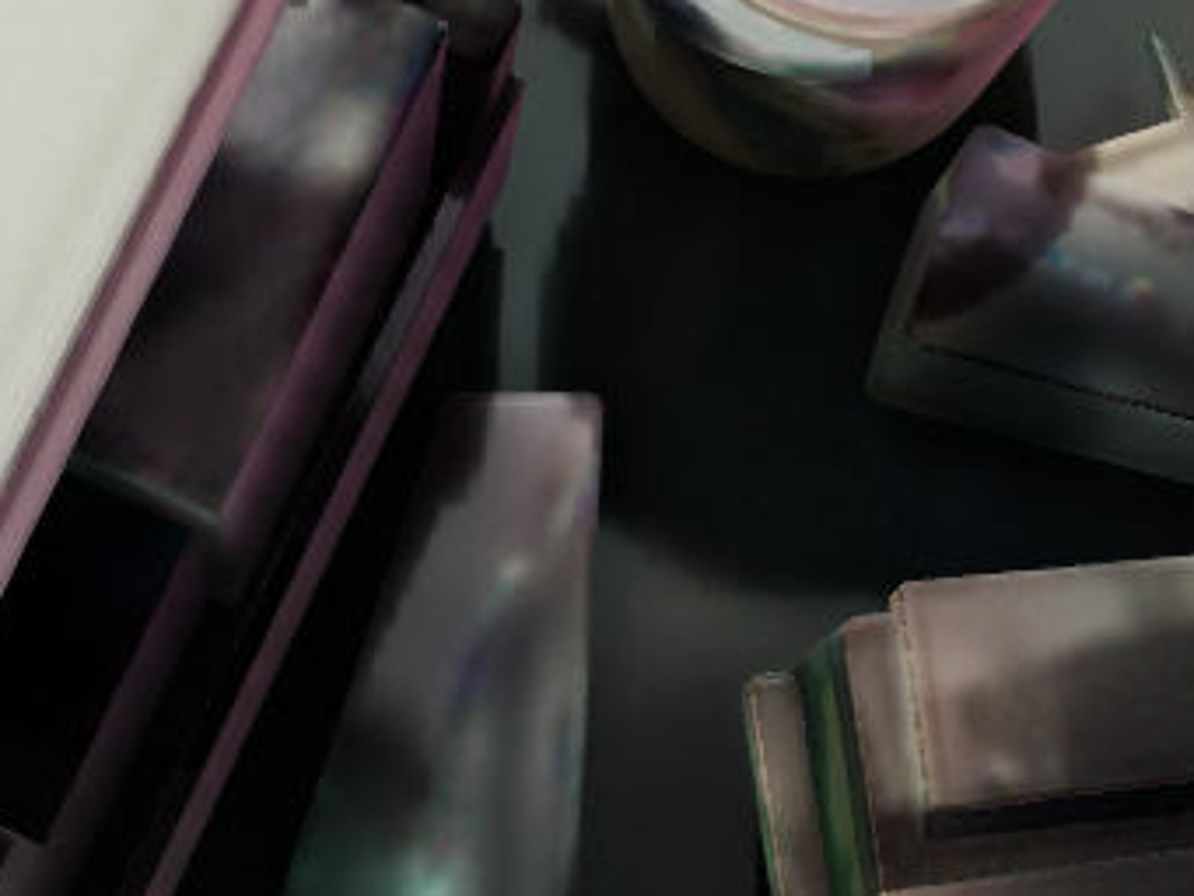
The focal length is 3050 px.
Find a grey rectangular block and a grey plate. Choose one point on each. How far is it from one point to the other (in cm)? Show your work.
Grey rectangular block: pixel (1104, 323), depth ~ 31.1 cm
Grey plate: pixel (456, 792), depth ~ 32.8 cm
Offset in the image plane ~ 8.1 cm
Depth offset = 32.8 - 31.1 = 1.7 cm
Total distance = sqrt(offset in the image plane**2 + depth offset**2) = sqrt(8.1**2 + 1.7**2) = 8.3 cm
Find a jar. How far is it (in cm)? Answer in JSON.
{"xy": [702, 92], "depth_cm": 32.6}
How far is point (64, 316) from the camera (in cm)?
19.8
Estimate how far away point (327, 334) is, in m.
0.300
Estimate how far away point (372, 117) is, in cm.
28.4
